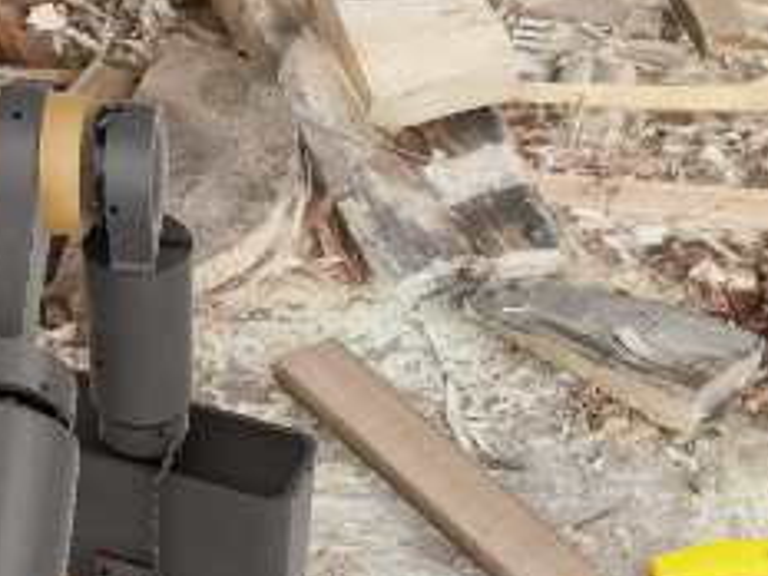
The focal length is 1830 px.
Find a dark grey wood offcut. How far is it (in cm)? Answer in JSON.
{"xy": [637, 359], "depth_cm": 114.1}
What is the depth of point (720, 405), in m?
1.158
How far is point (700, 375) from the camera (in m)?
1.132
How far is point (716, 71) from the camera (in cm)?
145.3
